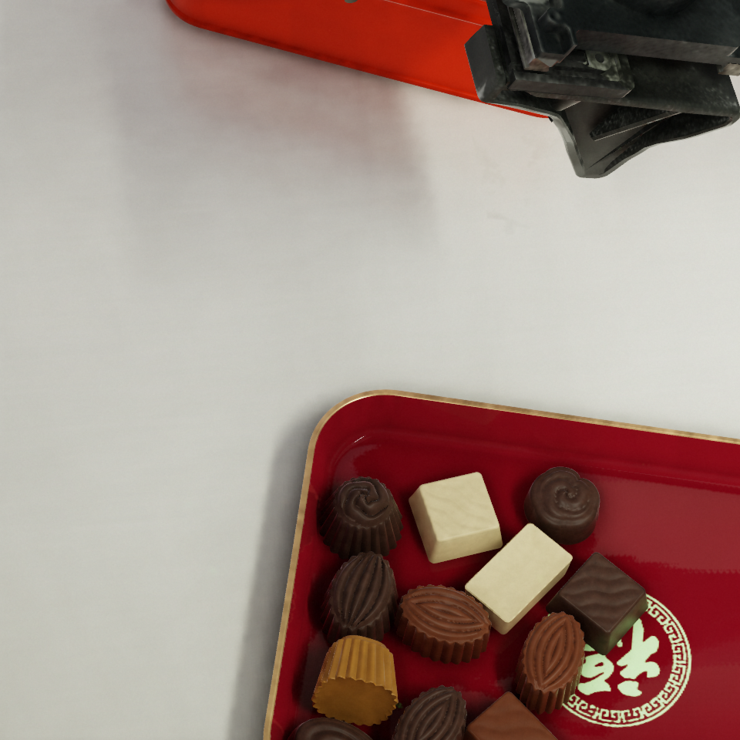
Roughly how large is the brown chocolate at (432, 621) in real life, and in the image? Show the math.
Real size ≈ 3.4 cm
Edge pixels: (396, 614), (489, 634)
Apparent size = √((489 - 396)² + (634 - 614)²) = 95 px
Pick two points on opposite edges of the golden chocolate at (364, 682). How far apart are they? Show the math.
Real size ≈ 2.8 cm
Edge pixels: (321, 668), (397, 694)
Apparent size = √((397 - 321)² + (694 - 668)²) = 80 px
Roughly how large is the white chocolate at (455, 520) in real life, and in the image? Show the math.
Real size ≈ 2.9 cm
Edge pixels: (445, 479), (464, 556)
Apparent size = √((464 - 445)² + (556 - 479)²) = 79 px
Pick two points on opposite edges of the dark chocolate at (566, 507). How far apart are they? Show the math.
Real size ≈ 2.8 cm
Edge pixels: (532, 483), (595, 527)
Apparent size = √((595 - 532)² + (527 - 483)²) = 77 px
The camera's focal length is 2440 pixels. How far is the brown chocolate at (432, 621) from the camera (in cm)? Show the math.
Distance = focal length · real size / apparent size = 2440 · 3.4 / 95 = 87.3 cm
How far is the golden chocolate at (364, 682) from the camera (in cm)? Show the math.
Distance = focal length · real size / apparent size = 2440 · 2.8 / 80 = 85.4 cm
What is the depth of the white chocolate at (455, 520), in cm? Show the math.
Distance = focal length · real size / apparent size = 2440 · 2.9 / 79 = 89.6 cm
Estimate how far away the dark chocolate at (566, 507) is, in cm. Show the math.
Distance = focal length · real size / apparent size = 2440 · 2.8 / 77 = 88.7 cm
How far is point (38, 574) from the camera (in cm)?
87.3
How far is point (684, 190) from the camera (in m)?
0.990
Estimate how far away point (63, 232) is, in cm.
94.7
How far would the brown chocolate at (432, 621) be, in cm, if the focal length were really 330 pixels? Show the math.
Distance = focal length · real size / apparent size = 330 · 3.4 / 95 = 11.8 cm
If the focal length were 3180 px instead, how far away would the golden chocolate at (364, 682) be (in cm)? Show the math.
Distance = focal length · real size / apparent size = 3180 · 2.8 / 80 = 111.3 cm
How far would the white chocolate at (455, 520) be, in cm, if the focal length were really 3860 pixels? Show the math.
Distance = focal length · real size / apparent size = 3860 · 2.9 / 79 = 141.7 cm
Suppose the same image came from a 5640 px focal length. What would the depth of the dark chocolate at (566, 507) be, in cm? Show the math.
Distance = focal length · real size / apparent size = 5640 · 2.8 / 77 = 205.1 cm
